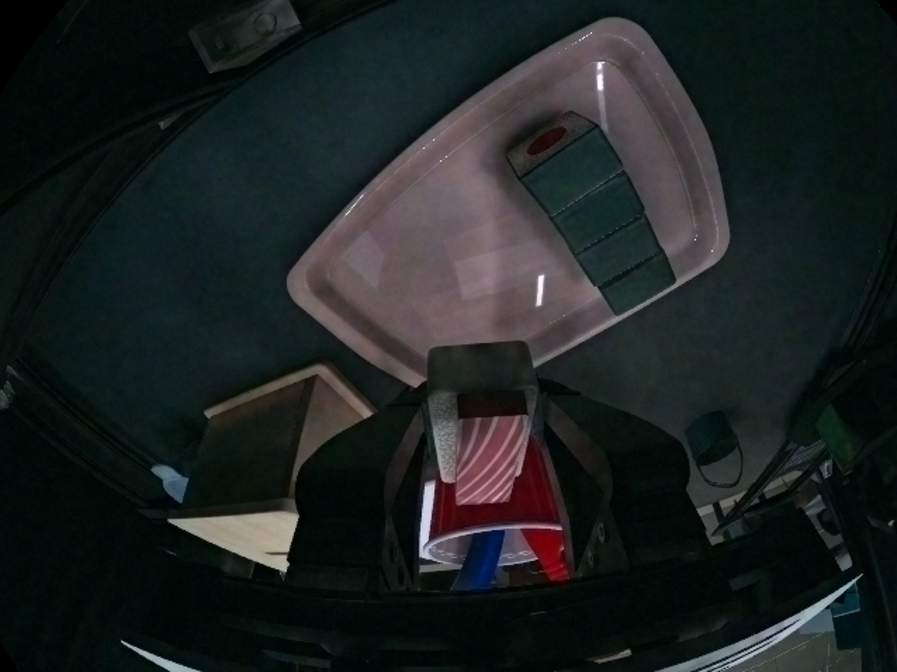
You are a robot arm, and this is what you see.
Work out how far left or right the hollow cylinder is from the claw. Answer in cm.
23.8 cm right or so.
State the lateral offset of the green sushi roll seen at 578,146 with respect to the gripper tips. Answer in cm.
That's 3.6 cm right.
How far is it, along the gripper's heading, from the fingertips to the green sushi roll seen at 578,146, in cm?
Roughly 1.7 cm ahead of the tips.
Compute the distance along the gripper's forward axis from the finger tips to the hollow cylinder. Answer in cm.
About 8.9 cm, forward only.
